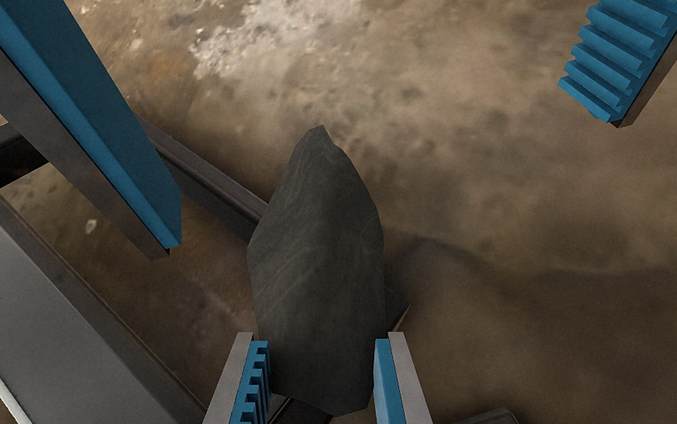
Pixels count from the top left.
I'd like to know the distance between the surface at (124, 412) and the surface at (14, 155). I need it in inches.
6.2
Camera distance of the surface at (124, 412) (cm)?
12.5
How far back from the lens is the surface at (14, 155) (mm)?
195
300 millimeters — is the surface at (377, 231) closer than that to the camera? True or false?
true
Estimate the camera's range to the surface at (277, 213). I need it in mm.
123
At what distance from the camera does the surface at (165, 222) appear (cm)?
6.5
